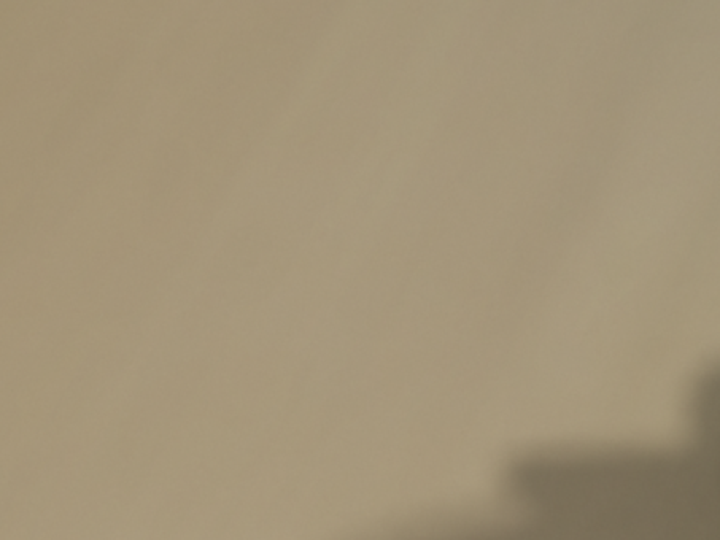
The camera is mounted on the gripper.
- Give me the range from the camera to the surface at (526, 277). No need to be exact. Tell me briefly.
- Looks like 0.18 m.
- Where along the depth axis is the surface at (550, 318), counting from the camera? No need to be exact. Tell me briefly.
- It's about 0.17 m away.
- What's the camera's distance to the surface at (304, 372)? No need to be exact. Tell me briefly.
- Approximately 0.17 m.
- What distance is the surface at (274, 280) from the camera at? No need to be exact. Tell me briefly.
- About 0.18 m.
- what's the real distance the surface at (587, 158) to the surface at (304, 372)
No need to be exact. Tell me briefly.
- Best guess: 0.05 m.
